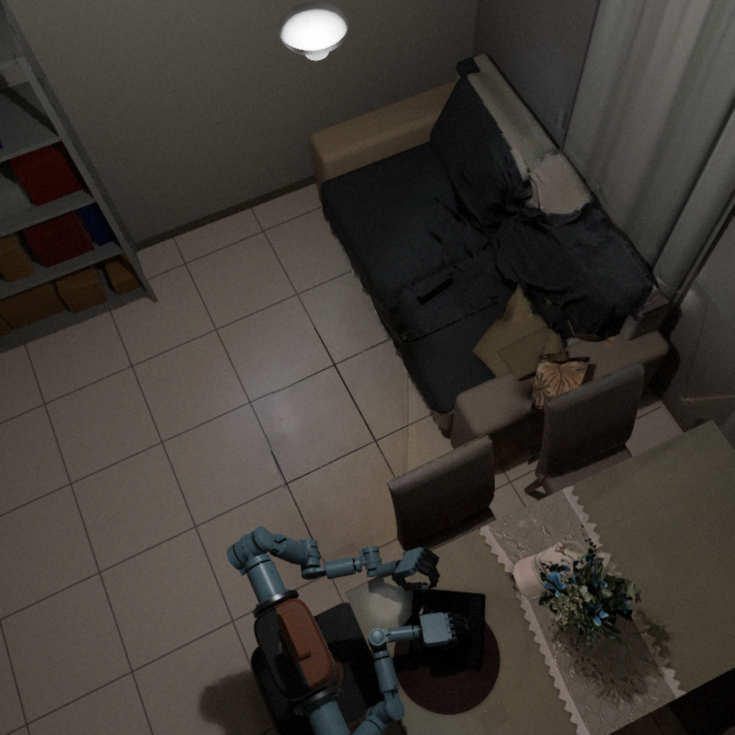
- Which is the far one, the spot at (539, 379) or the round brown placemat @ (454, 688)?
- the spot at (539, 379)
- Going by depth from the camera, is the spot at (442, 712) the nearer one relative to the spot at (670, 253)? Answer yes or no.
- yes
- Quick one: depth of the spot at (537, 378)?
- 3.49 m
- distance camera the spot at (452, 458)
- 2.97 m
